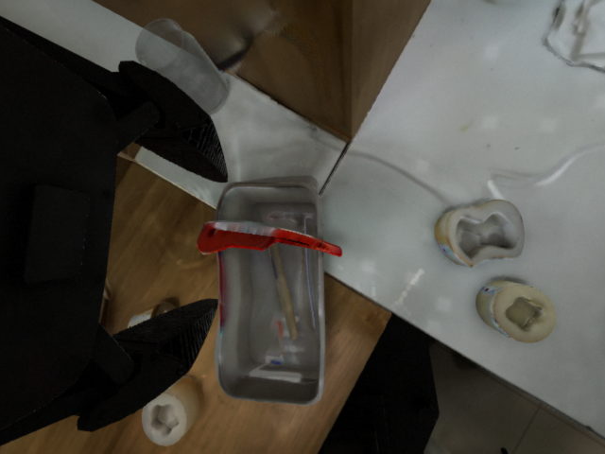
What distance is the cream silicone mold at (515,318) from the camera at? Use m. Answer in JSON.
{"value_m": 0.254}
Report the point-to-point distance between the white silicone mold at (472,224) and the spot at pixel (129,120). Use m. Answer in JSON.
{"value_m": 0.334}
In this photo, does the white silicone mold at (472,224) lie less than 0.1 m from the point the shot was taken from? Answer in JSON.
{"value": false}
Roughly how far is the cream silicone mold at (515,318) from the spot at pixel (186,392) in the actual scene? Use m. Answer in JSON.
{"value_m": 0.432}
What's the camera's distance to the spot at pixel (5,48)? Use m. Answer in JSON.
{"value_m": 0.049}
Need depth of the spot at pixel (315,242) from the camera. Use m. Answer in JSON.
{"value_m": 0.259}
